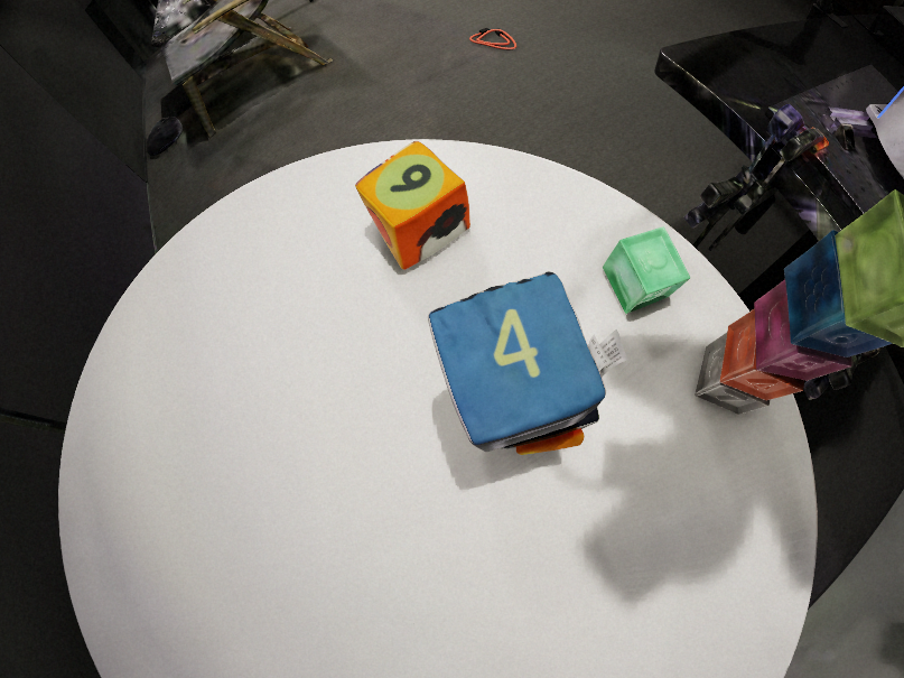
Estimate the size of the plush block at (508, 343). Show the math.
True size ≈ 8.5 cm
Edge pixels: (487, 288), (544, 433)
Apparent size = √((544 − 487)² + (433 − 288)²) = 156 px
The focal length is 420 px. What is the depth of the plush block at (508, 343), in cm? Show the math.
Distance from the camera = focal length × true size / apparent size = 420 × 8.5 / 156 = 22.9 cm
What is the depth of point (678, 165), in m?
1.220
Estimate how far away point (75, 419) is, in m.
0.435
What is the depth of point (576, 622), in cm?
30.4
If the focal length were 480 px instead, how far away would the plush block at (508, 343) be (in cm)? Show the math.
Distance from the camera = focal length × true size / apparent size = 480 × 8.5 / 156 = 26.2 cm
